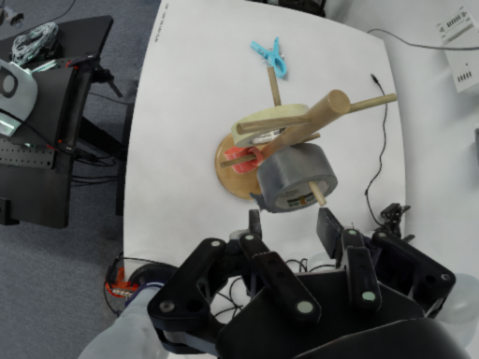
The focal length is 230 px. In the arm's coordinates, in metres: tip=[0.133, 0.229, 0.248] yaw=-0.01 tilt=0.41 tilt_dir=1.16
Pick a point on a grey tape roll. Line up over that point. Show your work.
Grey tape roll: pixel (312, 165)
Where the gripper would land: (232, 206)
Gap right in the picture ≈ 0.064 m
Gap up in the picture ≈ 0.054 m
Picture right, in the arm's axes = (cos(yaw), sin(yaw)) = (cos(-0.01), sin(-0.01)) = (1.000, -0.010)
Picture up, in the arm's axes = (-sin(yaw), cos(yaw)) = (0.010, 1.000)
Move = gap right × picture right + gap up × picture up = 0.064 × (1.000, -0.010) + 0.054 × (0.010, 1.000) = (0.065, 0.053) m
Target = tip + move = (0.133, 0.229) + (0.065, 0.053) = (0.198, 0.282) m
Distance to move = √(0.065² + 0.053²) = 0.084 m
Lined up before moving (within 0.02 m)? 0.084 ≥ 0.02, so no
